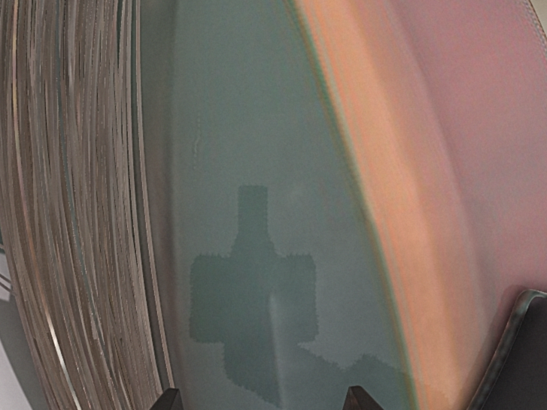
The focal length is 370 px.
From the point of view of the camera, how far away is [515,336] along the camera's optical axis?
0.480 ft

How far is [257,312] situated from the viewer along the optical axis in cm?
14.8

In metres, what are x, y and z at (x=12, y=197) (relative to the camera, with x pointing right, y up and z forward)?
(-0.113, 0.000, 0.133)

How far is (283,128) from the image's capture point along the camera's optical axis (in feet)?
0.48

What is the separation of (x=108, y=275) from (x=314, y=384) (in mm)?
100

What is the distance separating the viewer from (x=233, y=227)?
0.15 meters

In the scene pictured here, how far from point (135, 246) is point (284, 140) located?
0.245 feet

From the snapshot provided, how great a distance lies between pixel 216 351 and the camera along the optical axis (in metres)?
0.15

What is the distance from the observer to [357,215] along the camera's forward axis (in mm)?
149

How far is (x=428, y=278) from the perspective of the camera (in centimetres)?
15.3

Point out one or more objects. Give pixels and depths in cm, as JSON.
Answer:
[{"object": "thin brown strands", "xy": [73, 219], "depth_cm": 12.9}, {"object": "black phone", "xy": [522, 375], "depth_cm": 14.9}]

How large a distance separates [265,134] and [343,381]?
4.47 inches

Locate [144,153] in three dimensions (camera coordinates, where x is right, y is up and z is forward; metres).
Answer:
(-0.052, 0.020, 0.142)

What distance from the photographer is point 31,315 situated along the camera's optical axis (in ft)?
0.45

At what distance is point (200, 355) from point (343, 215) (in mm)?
84
